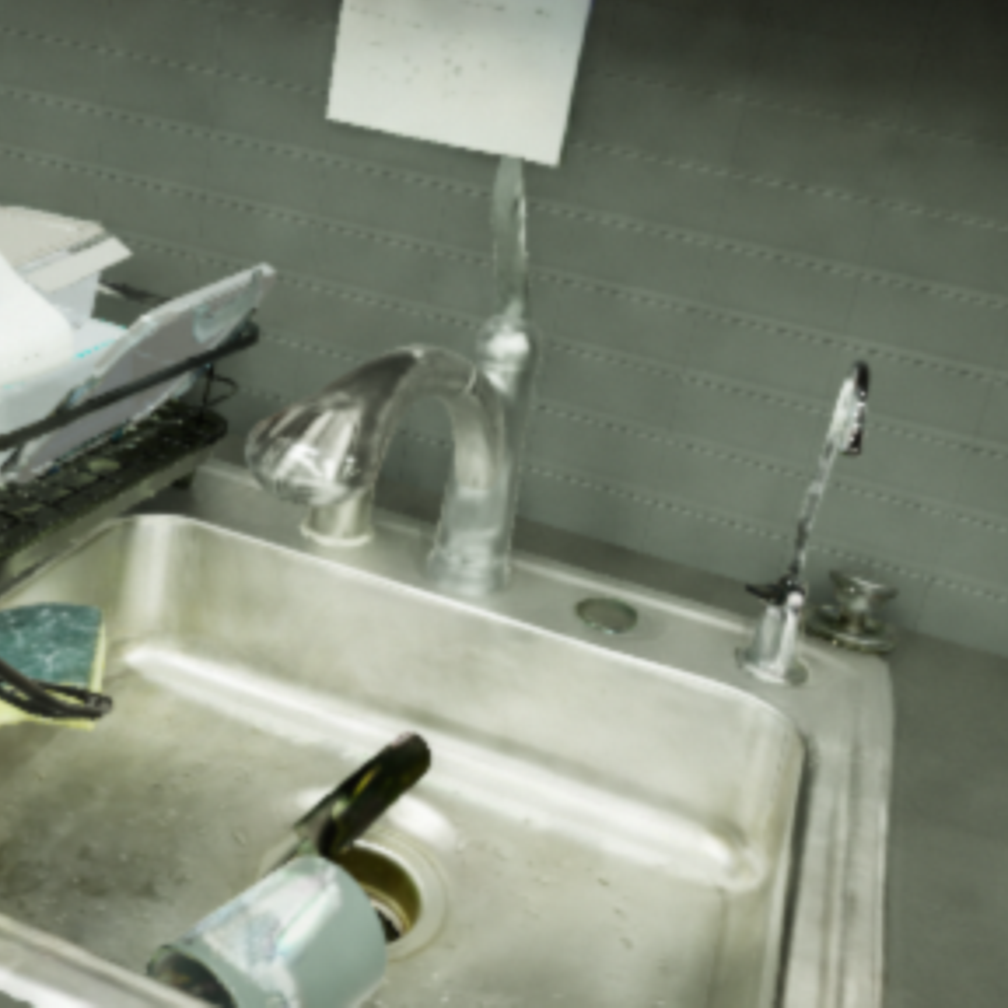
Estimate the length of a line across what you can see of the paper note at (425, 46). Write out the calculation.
True size ≈ 17.8 cm
Edges: (339, 30), (580, 75)
Size in the image = √((580 - 339)² + (75 - 30)²) = 245 px
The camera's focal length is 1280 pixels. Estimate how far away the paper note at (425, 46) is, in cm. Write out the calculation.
Depth = focal length × true size / size in the image = 1280 × 17.8 / 245 = 93.0 cm
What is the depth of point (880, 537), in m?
0.890
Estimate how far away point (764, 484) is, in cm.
90.9
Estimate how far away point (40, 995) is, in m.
0.496
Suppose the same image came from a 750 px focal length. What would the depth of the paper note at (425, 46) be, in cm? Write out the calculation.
Depth = focal length × true size / size in the image = 750 × 17.8 / 245 = 54.5 cm
